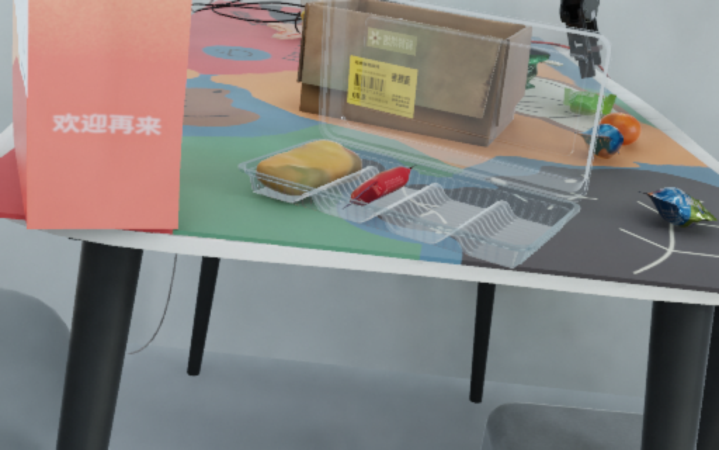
viewer distance to the blue green packet @ x=684, y=217: 666 mm
viewer distance to the red candy bar @ x=396, y=179: 645 mm
viewer distance to the white orange paper bag @ x=127, y=96: 530 mm
viewer distance to point x=9, y=69: 1730 mm
